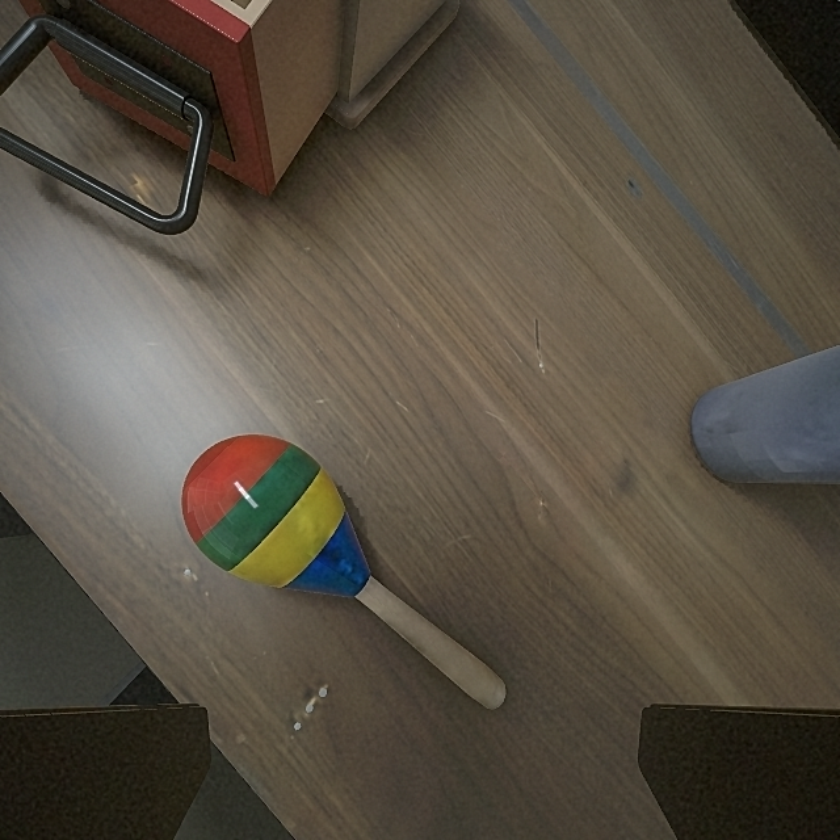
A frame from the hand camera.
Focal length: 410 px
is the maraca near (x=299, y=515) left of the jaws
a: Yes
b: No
a: Yes
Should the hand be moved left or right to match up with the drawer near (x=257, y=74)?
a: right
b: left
b: left
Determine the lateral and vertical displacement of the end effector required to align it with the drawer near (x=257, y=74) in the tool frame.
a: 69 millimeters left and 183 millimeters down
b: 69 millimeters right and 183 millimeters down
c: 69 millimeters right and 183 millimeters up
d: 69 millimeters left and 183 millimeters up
d: 69 millimeters left and 183 millimeters up
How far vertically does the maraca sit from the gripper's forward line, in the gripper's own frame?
3 millimeters up
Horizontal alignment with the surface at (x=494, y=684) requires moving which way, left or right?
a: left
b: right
b: right
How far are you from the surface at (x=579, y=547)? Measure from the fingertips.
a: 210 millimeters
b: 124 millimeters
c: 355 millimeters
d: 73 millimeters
a: 210 millimeters
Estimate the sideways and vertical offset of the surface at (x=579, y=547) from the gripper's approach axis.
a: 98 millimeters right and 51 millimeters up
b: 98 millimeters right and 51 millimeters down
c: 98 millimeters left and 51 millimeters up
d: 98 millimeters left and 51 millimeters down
b: 98 millimeters right and 51 millimeters down
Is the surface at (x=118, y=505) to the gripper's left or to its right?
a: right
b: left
b: left
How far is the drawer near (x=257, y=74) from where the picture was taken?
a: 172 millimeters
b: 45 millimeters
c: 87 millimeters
a: 172 millimeters
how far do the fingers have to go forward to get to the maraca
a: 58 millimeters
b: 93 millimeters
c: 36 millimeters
b: 93 millimeters
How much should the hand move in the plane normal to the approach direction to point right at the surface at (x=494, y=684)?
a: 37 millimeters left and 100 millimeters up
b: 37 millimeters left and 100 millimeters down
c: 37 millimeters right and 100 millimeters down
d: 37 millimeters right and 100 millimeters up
c: 37 millimeters right and 100 millimeters down
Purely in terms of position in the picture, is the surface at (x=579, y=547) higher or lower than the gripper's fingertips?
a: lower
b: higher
b: higher
